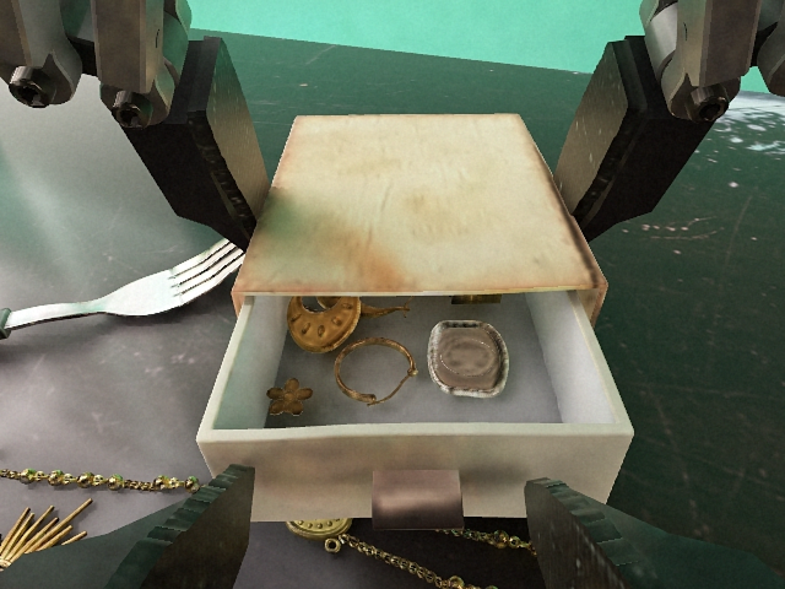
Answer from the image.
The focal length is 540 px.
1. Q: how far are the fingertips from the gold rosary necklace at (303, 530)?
~4.0 cm.
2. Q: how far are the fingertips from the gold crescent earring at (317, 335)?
~4.6 cm.
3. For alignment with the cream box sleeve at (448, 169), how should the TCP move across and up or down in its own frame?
1.5 cm right, 5.9 cm up.
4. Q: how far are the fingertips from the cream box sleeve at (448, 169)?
~8.3 cm.
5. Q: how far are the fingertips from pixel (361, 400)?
~2.9 cm.
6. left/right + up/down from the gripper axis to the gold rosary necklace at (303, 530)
1.9 cm left, 2.1 cm down.
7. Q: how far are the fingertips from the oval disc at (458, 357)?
~4.2 cm.
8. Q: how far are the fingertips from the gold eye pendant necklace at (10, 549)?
~8.8 cm.
